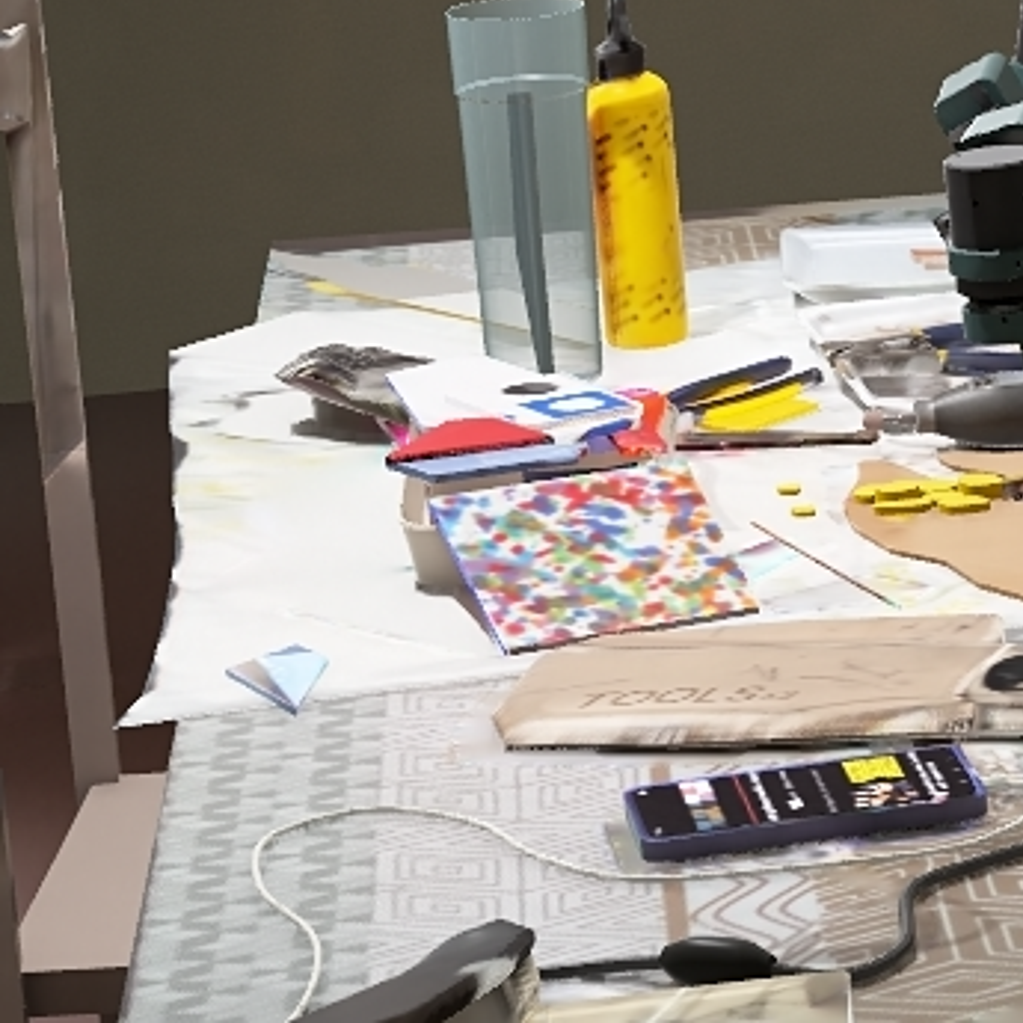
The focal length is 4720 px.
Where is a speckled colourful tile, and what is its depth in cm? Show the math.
Position in the image: (553, 594)
Endpoints: (465, 577), (722, 535)
Size in pixels = √((722 - 465)² + (577 - 535)²) = 260 px
Physical size ≈ 14.7 cm
Distance = focal length × physical size / size in pixels = 4720 × 14.7 / 260 = 266.9 cm
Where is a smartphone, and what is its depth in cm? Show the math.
Position in the image: (671, 831)
Endpoints: (628, 827), (978, 778)
Size in pixels = √((978 - 628)² + (827 - 778)²) = 353 px
Physical size ≈ 16.8 cm
Distance = focal length × physical size / size in pixels = 4720 × 16.8 / 353 = 224.6 cm
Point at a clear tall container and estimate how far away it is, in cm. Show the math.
Position in the image: (544, 173)
Endpoints: (468, 194), (593, 187)
Size in pixels = √((593 - 468)² + (194 - 187)²) = 125 px
Physical size ≈ 8.0 cm
Distance = focal length × physical size / size in pixels = 4720 × 8.0 / 125 = 302.1 cm
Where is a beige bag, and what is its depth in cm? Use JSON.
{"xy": [932, 662], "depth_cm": 240.0}
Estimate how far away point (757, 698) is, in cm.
236.6
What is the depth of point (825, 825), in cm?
220.5
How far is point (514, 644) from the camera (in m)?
2.514
